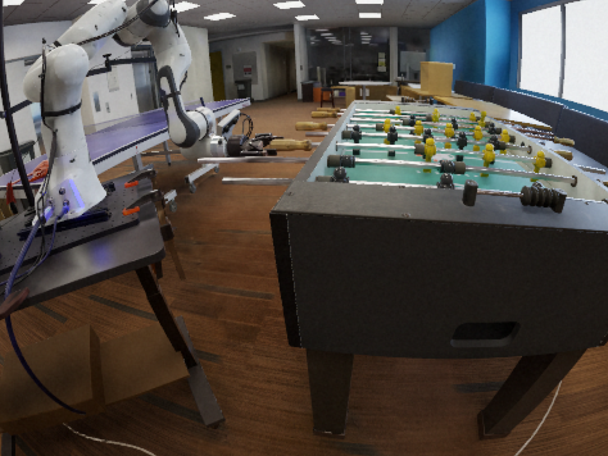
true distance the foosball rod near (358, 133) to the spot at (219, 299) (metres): 1.074
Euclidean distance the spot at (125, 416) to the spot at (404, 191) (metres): 1.259
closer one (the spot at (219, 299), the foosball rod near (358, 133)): foosball rod near (358, 133)
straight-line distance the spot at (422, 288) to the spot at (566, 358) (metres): 0.486
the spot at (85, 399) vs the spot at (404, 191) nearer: spot at (404, 191)
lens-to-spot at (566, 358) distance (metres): 0.450
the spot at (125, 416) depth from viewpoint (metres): 0.858
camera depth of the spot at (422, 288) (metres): 0.410
